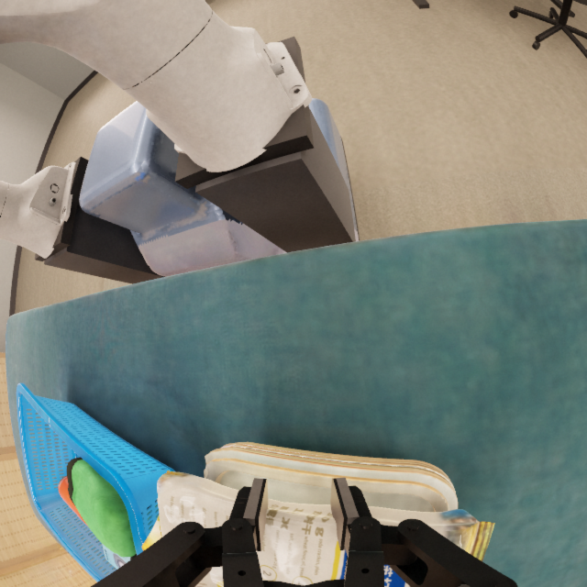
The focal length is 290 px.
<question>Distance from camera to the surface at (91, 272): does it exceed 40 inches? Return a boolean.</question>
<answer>false</answer>
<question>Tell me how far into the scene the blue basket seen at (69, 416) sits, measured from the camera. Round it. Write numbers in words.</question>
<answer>twelve inches</answer>
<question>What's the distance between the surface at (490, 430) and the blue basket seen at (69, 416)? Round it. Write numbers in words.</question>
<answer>twenty inches</answer>
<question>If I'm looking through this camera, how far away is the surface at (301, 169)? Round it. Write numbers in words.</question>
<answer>twelve inches</answer>
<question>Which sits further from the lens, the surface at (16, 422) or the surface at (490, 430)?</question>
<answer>the surface at (16, 422)</answer>
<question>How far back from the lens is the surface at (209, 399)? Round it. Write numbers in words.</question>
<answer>eleven inches</answer>
